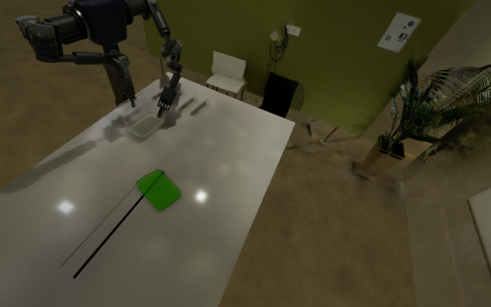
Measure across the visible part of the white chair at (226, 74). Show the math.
Physical span ≈ 42.4 cm
Edge pixels: (223, 89), (231, 56)
Span in the image = sqrt((231 - 223)^2 + (89 - 56)^2) = 34 px
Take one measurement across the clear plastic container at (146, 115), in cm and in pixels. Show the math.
Physical span ≈ 19.5 cm
Edge pixels: (136, 108), (152, 131)
Span in the image = sqrt((152 - 136)^2 + (131 - 108)^2) = 28 px
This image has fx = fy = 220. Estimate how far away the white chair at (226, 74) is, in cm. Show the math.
Distance from the camera = focal length * physical span / span in the image = 220 * 42.4 / 34 = 274.4 cm
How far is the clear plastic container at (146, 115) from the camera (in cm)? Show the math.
Distance from the camera = focal length * physical span / span in the image = 220 * 19.5 / 28 = 153.2 cm
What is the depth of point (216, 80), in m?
2.859
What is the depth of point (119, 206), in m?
1.123
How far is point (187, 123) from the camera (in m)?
1.586
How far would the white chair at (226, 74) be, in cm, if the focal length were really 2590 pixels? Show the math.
Distance from the camera = focal length * physical span / span in the image = 2590 * 42.4 / 34 = 3229.9 cm
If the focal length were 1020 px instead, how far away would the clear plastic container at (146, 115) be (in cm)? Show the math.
Distance from the camera = focal length * physical span / span in the image = 1020 * 19.5 / 28 = 710.4 cm
